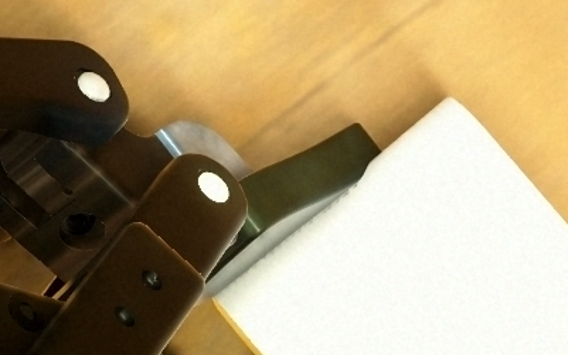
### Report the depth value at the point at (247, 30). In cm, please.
About 52.5 cm.

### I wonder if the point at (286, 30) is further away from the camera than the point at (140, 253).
Yes.

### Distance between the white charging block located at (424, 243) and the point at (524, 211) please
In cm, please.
About 1.4 cm.

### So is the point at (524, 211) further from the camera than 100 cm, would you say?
No.

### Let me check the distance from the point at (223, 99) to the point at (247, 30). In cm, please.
About 1.0 cm.

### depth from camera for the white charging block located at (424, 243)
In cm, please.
About 49.2 cm.

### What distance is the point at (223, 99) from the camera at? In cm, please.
About 52.3 cm.

